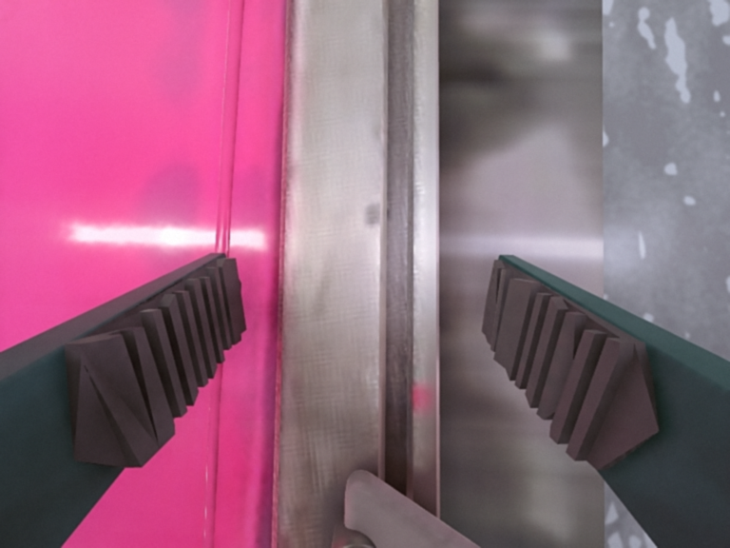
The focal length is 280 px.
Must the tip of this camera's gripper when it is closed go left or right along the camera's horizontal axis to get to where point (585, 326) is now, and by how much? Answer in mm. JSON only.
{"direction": "right", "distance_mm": 37}

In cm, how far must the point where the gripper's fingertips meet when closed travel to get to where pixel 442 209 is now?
4.9

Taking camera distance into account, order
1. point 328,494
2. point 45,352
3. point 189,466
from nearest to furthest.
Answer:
point 45,352
point 328,494
point 189,466

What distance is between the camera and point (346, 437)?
0.238 feet

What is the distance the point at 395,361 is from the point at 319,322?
0.02 m

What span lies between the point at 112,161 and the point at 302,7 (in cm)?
8.7

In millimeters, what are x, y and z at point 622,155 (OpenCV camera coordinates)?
(95, -44, 103)

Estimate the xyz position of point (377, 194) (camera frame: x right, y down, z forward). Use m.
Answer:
(0.004, -0.022, 0.076)

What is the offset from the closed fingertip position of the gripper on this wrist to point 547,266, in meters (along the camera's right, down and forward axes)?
(0.068, -0.009, 0.021)

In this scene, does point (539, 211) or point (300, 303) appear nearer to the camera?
point (300, 303)

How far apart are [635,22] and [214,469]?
0.738 ft

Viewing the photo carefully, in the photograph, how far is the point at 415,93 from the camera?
7.7 cm

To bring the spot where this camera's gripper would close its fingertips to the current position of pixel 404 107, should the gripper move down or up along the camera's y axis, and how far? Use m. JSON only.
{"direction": "up", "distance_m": 0.056}

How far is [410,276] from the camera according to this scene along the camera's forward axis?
77 millimetres

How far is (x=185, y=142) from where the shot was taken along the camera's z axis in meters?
0.10

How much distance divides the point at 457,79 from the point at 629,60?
0.06 meters

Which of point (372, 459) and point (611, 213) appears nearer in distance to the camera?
point (372, 459)

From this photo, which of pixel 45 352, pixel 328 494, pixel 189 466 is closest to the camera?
pixel 45 352

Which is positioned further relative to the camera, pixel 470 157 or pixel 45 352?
pixel 470 157

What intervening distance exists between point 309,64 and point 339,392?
0.09 m

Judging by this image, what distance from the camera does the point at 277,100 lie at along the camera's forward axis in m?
0.10

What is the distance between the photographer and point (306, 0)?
79 millimetres

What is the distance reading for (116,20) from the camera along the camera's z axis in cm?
10.7

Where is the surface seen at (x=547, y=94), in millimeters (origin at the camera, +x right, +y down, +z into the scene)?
(70, -68, 105)

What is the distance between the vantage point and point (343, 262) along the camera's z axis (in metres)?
0.07

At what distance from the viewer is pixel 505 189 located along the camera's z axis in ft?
0.34

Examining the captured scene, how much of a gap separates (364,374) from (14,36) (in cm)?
18.4
